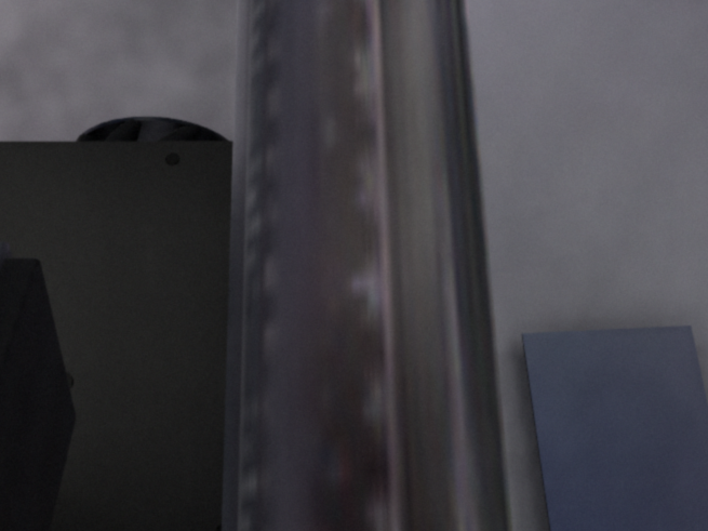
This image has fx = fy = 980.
Input: what is distance between the point at (653, 388) and the point at (230, 95)
(in metres)
Output: 0.932 m
Input: Am I right that the point at (90, 439) is closer to the camera than the point at (648, 467), or not? (Y/N)
Output: N
Input: Okay, the point at (185, 91) versus the point at (653, 388): which one's closer to the camera?
Output: the point at (653, 388)
Input: Which is nearer to the camera, would you say: the point at (142, 436) or the point at (230, 95)?
Output: the point at (142, 436)
Input: camera to the point at (63, 322) distance pls
(in metres)
Output: 0.636 m
